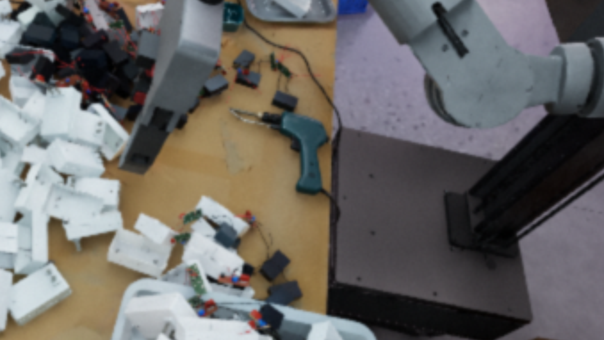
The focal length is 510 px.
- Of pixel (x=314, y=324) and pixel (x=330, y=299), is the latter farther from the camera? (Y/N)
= Y
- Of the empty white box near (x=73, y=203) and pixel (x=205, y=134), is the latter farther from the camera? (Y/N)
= Y
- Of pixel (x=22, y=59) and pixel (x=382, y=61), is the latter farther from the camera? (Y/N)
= Y
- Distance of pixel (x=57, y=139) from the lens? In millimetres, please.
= 757
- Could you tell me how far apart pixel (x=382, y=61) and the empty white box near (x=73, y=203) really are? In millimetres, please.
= 1936
